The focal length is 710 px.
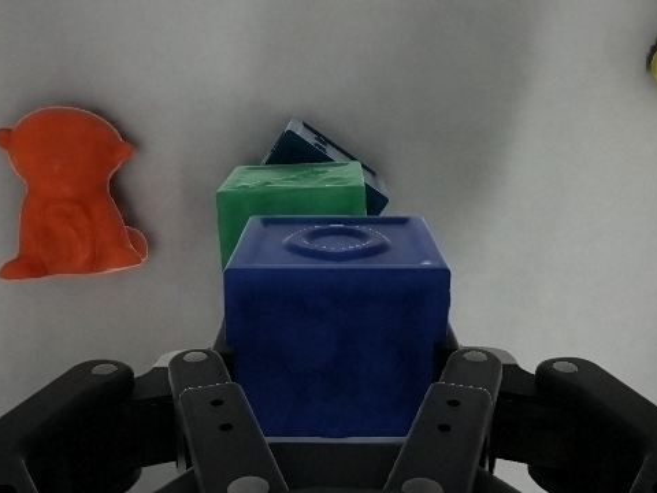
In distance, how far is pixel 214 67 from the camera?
34.4cm

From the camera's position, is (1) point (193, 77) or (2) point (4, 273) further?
(1) point (193, 77)

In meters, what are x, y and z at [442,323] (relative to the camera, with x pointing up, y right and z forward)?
(-0.018, 0.027, 0.166)

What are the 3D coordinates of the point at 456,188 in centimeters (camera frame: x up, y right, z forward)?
(3.0, 6.5, 35.9)

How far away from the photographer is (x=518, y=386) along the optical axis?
152 mm

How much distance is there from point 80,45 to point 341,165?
0.484 ft

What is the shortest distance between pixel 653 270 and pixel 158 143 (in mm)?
266

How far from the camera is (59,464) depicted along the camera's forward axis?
0.431ft

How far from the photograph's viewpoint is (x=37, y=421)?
12.9cm

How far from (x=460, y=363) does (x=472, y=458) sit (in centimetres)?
4.1

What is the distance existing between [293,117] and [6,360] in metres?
0.209

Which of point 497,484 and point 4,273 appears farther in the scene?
point 4,273

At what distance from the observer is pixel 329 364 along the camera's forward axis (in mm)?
172

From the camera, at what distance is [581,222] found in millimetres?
364

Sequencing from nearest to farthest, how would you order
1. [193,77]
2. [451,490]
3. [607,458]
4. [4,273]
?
1. [451,490]
2. [607,458]
3. [4,273]
4. [193,77]

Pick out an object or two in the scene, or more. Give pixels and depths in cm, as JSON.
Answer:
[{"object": "orange toy", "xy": [81, 244], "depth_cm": 32.6}]

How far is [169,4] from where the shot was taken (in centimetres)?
33.6

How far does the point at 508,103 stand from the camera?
34.7 centimetres
